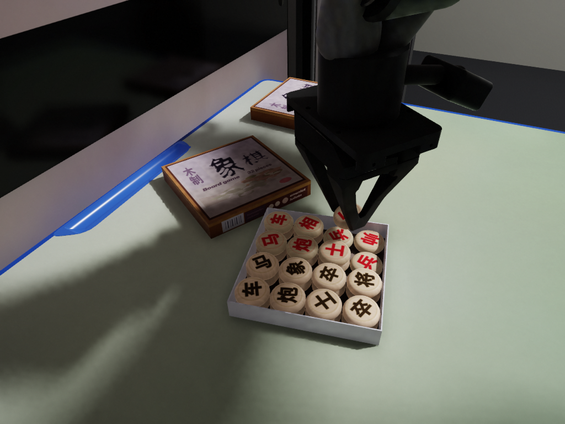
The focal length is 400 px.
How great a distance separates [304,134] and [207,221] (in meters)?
0.124

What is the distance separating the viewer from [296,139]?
312 mm

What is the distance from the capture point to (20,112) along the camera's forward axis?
0.333 meters

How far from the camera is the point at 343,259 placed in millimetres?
326

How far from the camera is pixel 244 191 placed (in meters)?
0.396

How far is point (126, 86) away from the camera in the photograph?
42.1 cm

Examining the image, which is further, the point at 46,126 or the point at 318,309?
the point at 46,126

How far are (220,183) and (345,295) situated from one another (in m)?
0.172

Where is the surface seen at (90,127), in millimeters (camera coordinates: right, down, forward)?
(-188, -83, 396)

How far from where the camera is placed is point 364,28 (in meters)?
0.217

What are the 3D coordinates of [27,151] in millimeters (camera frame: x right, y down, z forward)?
(-219, -52, 347)

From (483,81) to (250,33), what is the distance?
391 mm

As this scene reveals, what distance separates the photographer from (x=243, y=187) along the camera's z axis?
1.317ft

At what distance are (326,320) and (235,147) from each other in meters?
0.248

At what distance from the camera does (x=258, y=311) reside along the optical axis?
29.3 cm

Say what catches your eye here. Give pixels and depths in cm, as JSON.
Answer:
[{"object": "printed box lid", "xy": [251, 178], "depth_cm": 41.3}]

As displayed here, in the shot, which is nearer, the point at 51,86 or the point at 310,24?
the point at 51,86

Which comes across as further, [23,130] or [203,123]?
[203,123]
